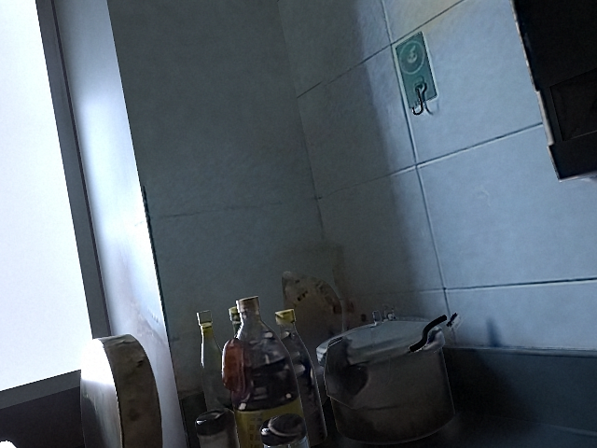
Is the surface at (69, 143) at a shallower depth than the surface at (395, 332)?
no
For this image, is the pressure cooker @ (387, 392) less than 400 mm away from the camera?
no
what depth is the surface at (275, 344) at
859 mm
